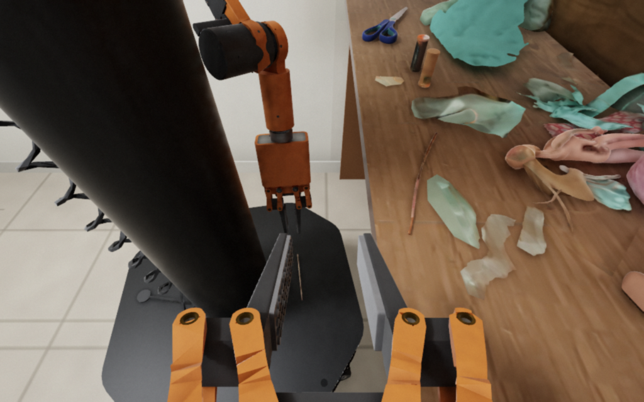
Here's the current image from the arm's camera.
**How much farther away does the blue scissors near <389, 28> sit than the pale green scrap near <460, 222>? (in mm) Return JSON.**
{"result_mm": 316}

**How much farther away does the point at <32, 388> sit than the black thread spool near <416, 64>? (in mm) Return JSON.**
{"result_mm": 325}

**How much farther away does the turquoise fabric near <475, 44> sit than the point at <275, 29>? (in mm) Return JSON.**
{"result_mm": 215}

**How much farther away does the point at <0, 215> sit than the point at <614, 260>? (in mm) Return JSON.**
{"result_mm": 958}

